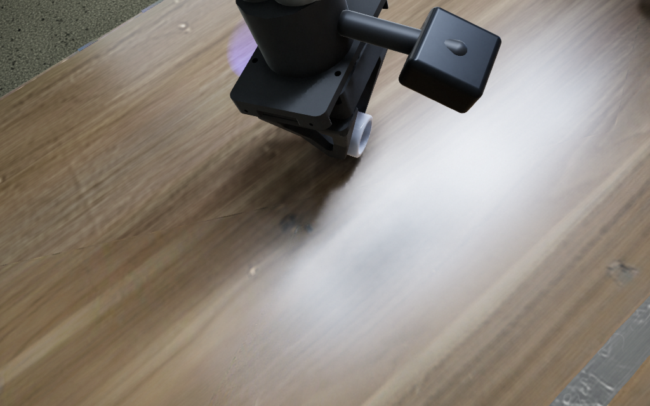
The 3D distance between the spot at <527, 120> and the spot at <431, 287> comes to 0.16 m.
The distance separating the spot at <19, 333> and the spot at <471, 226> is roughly 0.33 m.
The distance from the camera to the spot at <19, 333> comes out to 0.36 m.
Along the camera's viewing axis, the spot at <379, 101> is 0.42 m out.
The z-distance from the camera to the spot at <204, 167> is 0.40 m.
